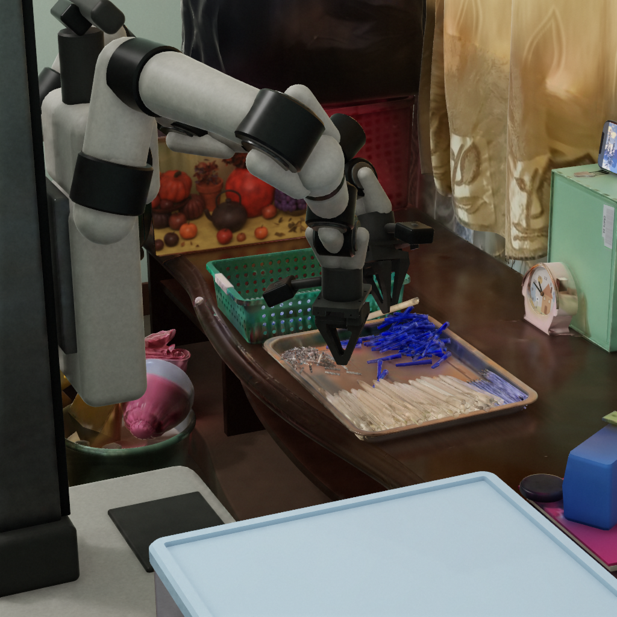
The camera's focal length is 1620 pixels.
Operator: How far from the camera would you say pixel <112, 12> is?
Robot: 2.03 m
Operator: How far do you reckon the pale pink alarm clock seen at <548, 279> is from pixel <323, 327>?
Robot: 0.52 m
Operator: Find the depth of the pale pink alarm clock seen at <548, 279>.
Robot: 2.60 m
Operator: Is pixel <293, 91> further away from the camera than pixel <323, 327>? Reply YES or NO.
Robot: NO
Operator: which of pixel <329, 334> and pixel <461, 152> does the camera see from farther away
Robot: pixel <461, 152>
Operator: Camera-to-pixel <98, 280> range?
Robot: 2.14 m
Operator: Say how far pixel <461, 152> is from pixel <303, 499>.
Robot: 0.70 m
